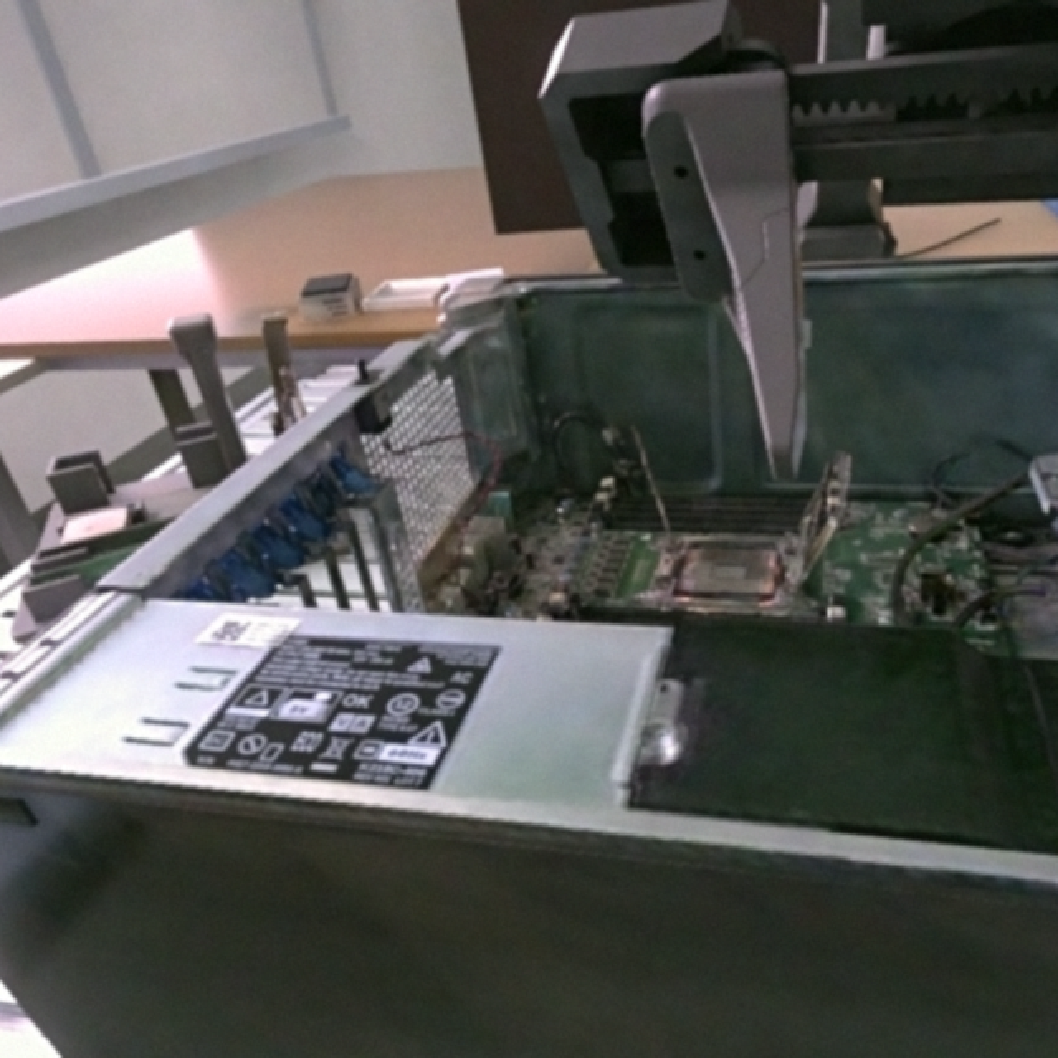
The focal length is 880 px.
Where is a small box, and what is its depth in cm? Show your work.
Pixel: (328, 295)
Edge pixels: (297, 301), (361, 292)
Size in pixels = sqrt((361 - 297)^2 + (301 - 292)^2) = 65 px
True size: about 10.8 cm
Distance from the camera = focal length * true size / size in pixels = 880 * 10.8 / 65 = 146.2 cm
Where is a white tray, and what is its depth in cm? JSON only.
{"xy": [394, 298], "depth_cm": 140.9}
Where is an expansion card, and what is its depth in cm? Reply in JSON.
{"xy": [280, 331], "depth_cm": 69.4}
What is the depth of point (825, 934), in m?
0.167
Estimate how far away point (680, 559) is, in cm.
52.3
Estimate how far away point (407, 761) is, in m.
0.196
